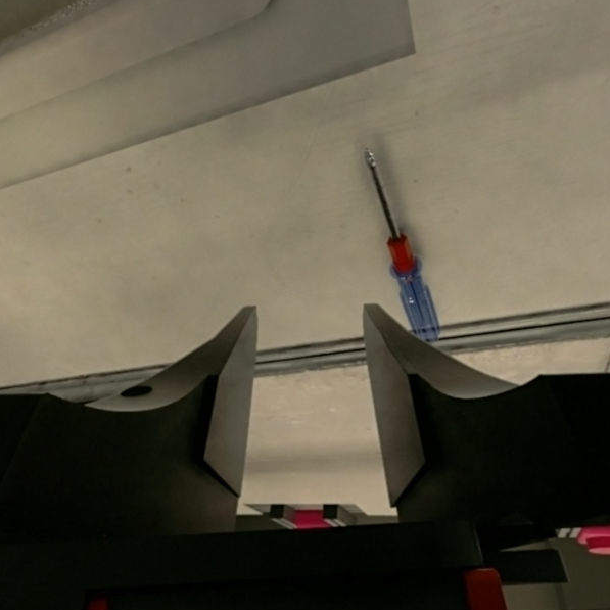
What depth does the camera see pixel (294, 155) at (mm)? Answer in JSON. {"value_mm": 203}
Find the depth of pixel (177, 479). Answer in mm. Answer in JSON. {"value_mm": 74}
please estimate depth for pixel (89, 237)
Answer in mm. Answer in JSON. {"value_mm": 269}
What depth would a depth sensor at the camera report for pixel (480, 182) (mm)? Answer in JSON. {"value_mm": 201}
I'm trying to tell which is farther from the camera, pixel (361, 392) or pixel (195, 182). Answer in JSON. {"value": "pixel (361, 392)"}
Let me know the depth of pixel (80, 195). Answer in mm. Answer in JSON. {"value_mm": 241}
